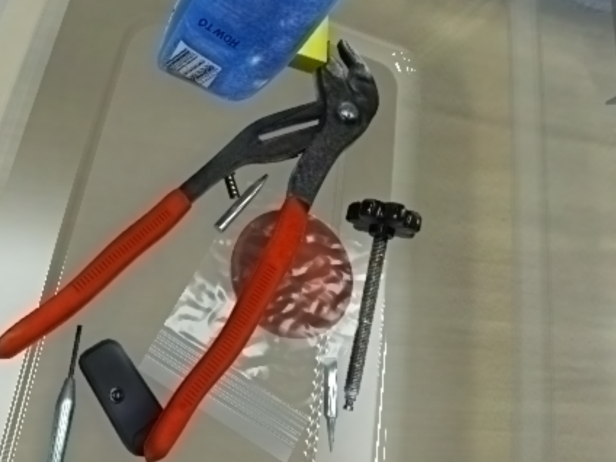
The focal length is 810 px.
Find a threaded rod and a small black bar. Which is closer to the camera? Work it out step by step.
Threaded rod: at (375, 223), depth: about 39.5 cm
Small black bar: at (125, 400), depth: about 33.2 cm
Compare the depths: 33.2 < 39.5
Closer to the camera: small black bar
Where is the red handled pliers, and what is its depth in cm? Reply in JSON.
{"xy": [342, 99], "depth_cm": 42.5}
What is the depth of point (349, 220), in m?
0.40
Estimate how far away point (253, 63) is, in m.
0.37
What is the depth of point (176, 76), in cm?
40.3
